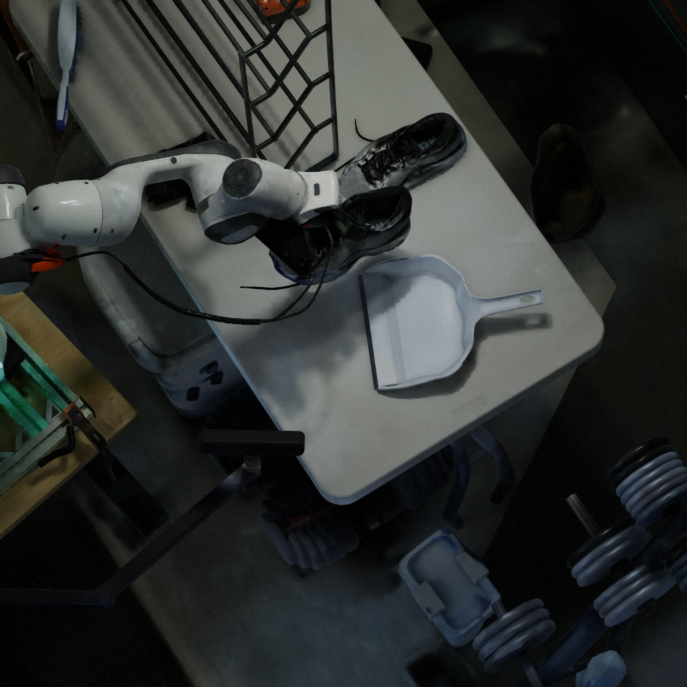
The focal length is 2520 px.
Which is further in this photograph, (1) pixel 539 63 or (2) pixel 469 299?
(1) pixel 539 63

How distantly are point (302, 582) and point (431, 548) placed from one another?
371 mm

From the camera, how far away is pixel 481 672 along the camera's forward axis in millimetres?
5323

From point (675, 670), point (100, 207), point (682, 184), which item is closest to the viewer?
point (100, 207)

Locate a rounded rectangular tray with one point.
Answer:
(438, 591)

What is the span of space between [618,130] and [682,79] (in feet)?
1.18

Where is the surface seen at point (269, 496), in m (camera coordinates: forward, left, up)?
(5.288, 0.156, -0.322)

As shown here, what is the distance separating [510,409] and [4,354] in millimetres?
1271

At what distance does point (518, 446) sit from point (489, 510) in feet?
0.52

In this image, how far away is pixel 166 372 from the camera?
16.251 ft

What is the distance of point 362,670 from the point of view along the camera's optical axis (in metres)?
5.34

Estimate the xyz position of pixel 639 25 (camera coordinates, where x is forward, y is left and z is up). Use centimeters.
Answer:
(545.1, -64.1, 68.9)

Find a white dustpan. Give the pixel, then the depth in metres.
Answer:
(424, 341), 4.663 metres

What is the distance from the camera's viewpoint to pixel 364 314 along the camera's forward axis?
4682 mm

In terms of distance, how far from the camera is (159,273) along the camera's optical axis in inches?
196.70

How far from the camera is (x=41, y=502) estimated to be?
4.74m

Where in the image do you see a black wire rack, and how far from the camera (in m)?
(313, 131), 4.623 m

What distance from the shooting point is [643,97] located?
5.69 meters

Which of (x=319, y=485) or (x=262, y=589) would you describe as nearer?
(x=319, y=485)

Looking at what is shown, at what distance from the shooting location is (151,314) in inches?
195.79
